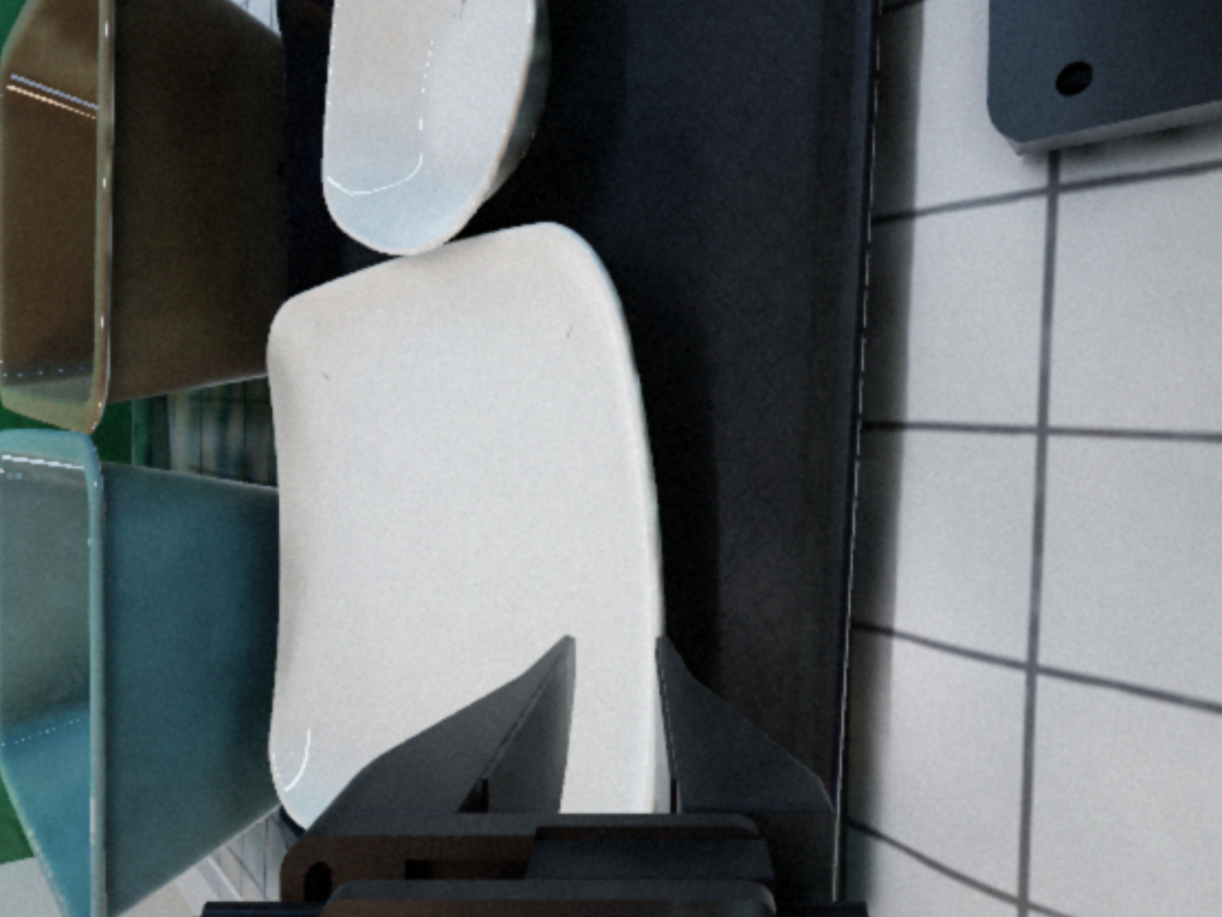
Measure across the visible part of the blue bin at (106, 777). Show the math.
Physical size ≈ 18.8 cm
Opposite edges: (135, 466), (138, 903)
Apparent size = sqrt((138 - 135)^2 + (903 - 466)^2) = 437 px
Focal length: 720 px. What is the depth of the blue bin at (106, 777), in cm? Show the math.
Distance = focal length * physical size / apparent size = 720 * 18.8 / 437 = 31.0 cm
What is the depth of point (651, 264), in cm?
20.8
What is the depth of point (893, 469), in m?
0.17
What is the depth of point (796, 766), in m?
0.11
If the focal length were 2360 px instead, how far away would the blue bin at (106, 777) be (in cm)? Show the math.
Distance = focal length * physical size / apparent size = 2360 * 18.8 / 437 = 101.5 cm
